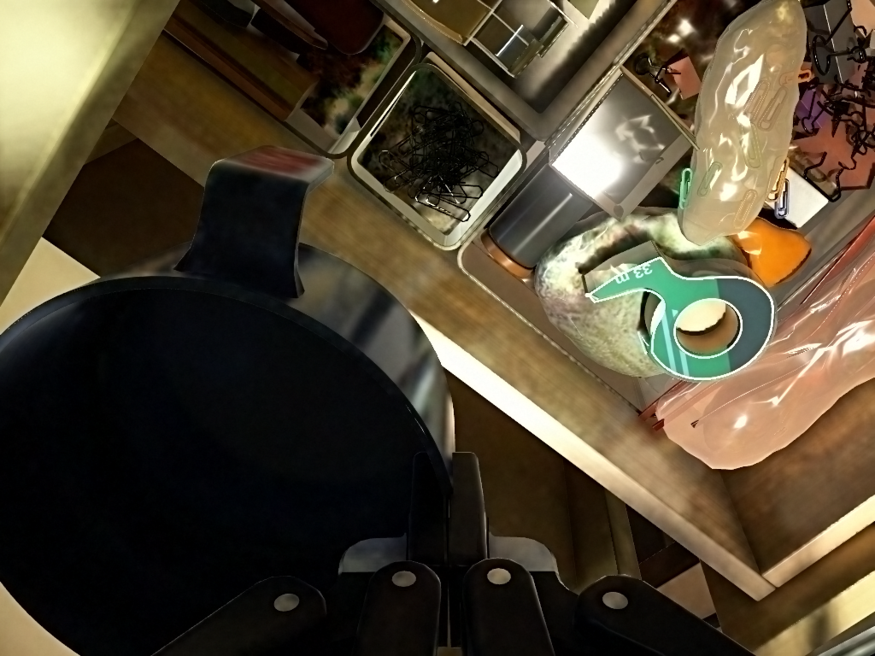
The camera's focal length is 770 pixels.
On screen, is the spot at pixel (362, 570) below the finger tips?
Yep.

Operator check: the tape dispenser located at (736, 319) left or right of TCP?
Right.

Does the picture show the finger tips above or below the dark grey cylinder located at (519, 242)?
Below.

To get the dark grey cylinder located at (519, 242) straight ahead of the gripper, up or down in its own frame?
Down.

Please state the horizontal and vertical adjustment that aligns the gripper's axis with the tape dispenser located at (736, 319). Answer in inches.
Right: 5.6 in / down: 1.7 in.

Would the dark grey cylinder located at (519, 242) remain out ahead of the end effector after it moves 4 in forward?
Yep.

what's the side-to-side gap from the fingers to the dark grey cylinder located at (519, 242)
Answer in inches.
Right: 1.6 in.

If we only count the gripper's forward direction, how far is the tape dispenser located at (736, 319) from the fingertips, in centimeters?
Around 20.2 cm.

